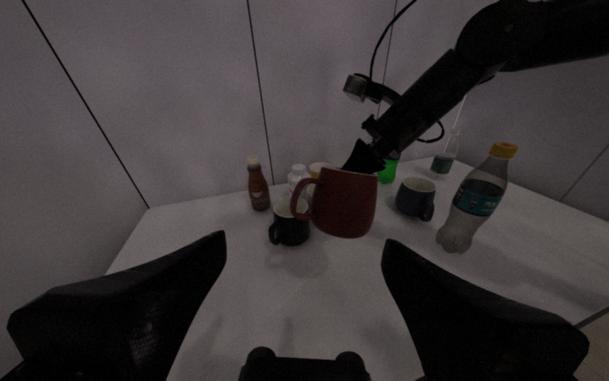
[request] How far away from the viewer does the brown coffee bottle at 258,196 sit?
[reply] Somewhere near 20.9 inches.
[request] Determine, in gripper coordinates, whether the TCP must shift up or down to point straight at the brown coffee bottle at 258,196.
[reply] To aim directly at the brown coffee bottle at 258,196, the end effector must shift, in its own frame, down.
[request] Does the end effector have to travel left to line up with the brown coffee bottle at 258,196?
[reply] yes
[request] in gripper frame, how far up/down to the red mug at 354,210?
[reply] For the arm to point straight at the red mug at 354,210, its up/down shift in gripper coordinates is 0.9 inches down.
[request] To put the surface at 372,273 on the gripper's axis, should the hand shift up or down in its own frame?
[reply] In gripper coordinates, the vertical direction toward the surface at 372,273 is down.
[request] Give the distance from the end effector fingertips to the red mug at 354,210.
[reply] I estimate 5.0 inches.
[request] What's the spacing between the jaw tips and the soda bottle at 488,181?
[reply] approx 14.7 inches
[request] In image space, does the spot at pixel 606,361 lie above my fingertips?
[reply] No.
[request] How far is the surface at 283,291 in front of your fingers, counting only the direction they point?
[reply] The surface at 283,291: 7.2 inches.
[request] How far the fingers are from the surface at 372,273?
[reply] The fingertips are 12.9 inches from the surface at 372,273.
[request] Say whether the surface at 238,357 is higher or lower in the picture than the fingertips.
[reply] In the picture, the surface at 238,357 appears lower than the fingertips.
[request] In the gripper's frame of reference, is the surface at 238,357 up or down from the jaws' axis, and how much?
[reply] Should be 9.8 inches down.
